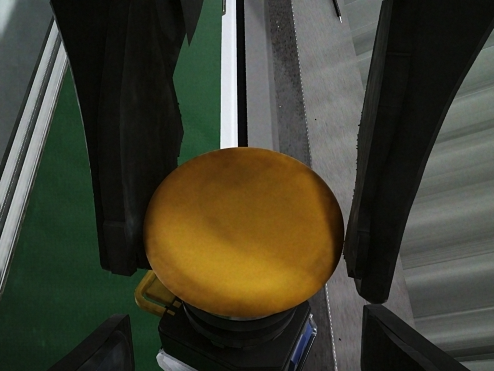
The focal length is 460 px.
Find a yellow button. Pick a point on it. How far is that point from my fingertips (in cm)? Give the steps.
Where the fingertips would meet: at (253, 338), depth ≈ 11.8 cm
Yellow button: at (255, 275), depth ≈ 7.4 cm
Forward = object depth - fingertip depth = 7.4 - 11.8 = -4.4 cm
Right of the fingertips ≈ 0.0 cm
Down from the fingertips ≈ -2.5 cm
Distance = √(forward² + right² + down²) = √((-4.4)² + 0.0² + (-2.5)²) = 5.1 cm
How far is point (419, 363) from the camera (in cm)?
8.3
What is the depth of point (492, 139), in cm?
108.9
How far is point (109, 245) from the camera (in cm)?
7.8
